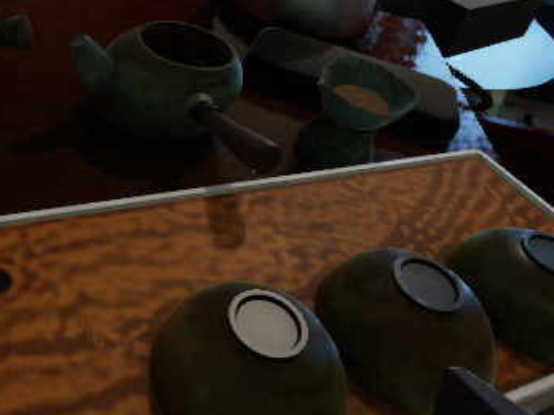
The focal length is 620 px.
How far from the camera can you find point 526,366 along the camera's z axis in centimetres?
30.7

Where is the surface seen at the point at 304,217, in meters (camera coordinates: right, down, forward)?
(0.012, 0.003, 0.340)

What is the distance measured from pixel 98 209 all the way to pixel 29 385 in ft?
0.321

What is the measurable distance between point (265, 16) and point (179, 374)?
41.5cm

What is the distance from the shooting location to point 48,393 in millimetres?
222

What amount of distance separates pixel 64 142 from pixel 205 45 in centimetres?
12.8

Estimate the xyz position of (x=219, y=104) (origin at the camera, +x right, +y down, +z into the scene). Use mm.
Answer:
(-39, -67, 388)

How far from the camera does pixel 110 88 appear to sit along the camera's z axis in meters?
0.375

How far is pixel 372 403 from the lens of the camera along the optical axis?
265mm

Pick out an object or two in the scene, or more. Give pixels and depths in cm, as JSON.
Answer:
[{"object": "green tea cup", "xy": [253, 387], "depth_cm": 22.2}, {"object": "green teapot", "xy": [170, 74], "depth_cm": 36.7}]

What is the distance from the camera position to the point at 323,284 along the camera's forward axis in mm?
298

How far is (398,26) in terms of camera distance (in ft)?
2.283

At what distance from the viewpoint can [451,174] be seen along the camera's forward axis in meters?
0.418

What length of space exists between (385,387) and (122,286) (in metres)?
0.114

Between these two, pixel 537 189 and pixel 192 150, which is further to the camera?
pixel 537 189

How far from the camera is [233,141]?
32.6 cm
